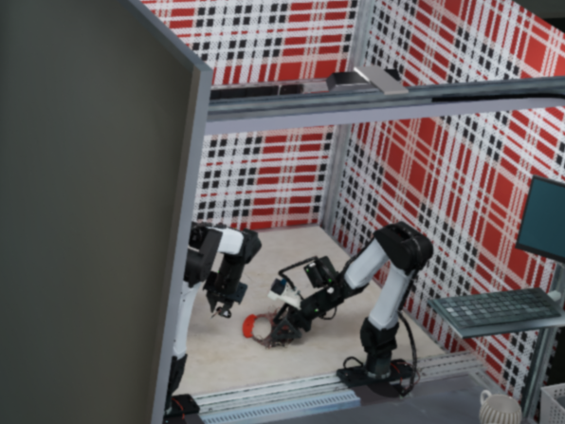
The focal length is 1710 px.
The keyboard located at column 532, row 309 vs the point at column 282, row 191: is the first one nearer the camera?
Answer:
yes
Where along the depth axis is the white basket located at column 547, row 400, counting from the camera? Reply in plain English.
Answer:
It's roughly 4.20 m from the lens.
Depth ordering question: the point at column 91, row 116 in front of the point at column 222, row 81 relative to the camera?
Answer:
yes
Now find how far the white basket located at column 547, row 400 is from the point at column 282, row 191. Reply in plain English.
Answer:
Close to 1.13 m.
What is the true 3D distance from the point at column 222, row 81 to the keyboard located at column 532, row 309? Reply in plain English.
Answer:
Best guess: 1.19 m.
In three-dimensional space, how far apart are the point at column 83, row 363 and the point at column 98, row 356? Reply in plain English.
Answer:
I get 0.08 m.
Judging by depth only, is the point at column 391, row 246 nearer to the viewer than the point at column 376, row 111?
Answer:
no
